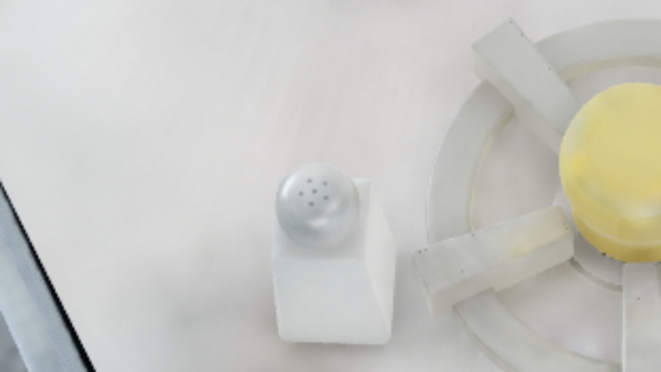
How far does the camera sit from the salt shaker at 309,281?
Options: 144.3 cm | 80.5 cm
80.5 cm
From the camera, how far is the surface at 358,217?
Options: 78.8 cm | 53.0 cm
78.8 cm
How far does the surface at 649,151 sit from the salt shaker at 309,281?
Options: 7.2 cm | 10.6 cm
10.6 cm
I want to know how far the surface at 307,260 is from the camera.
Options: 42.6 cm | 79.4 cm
79.4 cm
